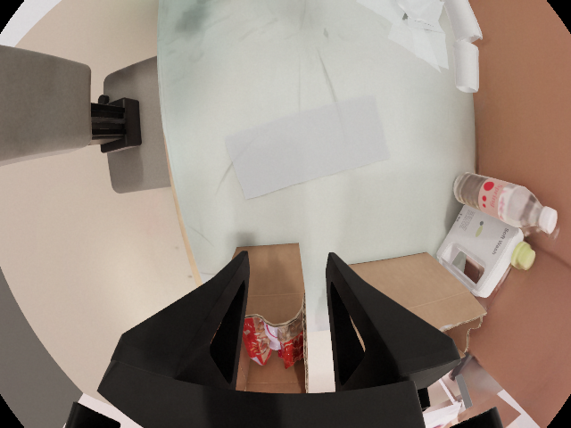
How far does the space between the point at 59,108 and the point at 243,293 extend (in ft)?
1.357

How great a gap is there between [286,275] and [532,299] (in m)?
0.439

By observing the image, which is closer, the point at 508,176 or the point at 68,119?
the point at 68,119

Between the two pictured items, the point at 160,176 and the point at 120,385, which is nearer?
the point at 120,385

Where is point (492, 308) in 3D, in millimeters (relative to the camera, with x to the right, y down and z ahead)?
(437, 201, 325)

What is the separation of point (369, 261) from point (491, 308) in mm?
312

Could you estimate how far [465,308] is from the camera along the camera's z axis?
23.8 cm

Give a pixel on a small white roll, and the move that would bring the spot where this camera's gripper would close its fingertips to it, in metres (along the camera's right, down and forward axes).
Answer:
[465,75], offset (0.310, -0.264, 0.150)

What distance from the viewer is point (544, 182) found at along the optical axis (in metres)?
0.191

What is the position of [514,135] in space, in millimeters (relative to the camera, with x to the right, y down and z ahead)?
(382, -132, 237)

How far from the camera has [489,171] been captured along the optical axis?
1.028 feet

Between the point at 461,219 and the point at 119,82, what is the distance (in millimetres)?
1059

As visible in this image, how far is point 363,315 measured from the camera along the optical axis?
0.061 meters

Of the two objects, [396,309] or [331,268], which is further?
[331,268]

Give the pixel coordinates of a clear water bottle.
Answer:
[467, 190]

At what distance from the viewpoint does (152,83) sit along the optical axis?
1.920ft

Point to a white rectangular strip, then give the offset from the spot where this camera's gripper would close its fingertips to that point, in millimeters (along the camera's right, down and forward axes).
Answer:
(339, 129), offset (82, -154, 220)

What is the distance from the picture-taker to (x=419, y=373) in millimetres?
37

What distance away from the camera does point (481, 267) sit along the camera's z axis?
0.363 metres

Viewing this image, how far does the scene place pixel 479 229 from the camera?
0.311 m
